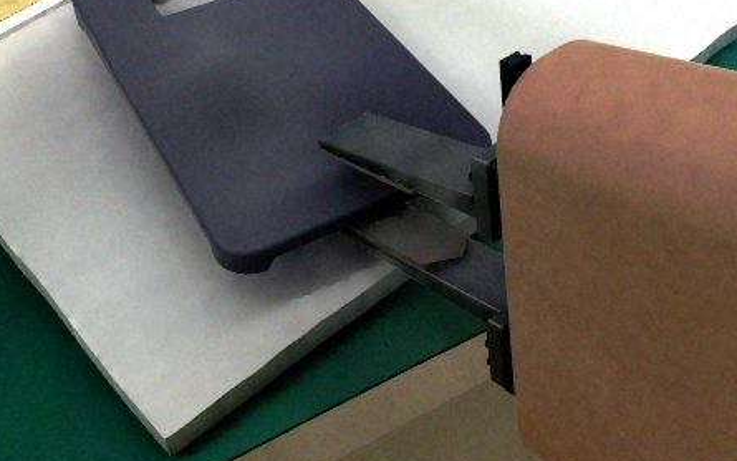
[request] Pixel (161,123) — depth? Reply in plain English.
[reply] The camera's distance to pixel (161,123) comes out to 36.2 cm.
[request] Calculate the distance from pixel (20,287) to pixel (679,296). Reply in plain English.
[reply] Measured in 3D, the distance from pixel (20,287) to pixel (679,296) is 26.6 cm.
[request] Depth-wise, which is further back, pixel (224,90) or pixel (222,224)? Reply in plain English.
[reply] Of pixel (224,90) and pixel (222,224), the camera is farther from pixel (224,90).
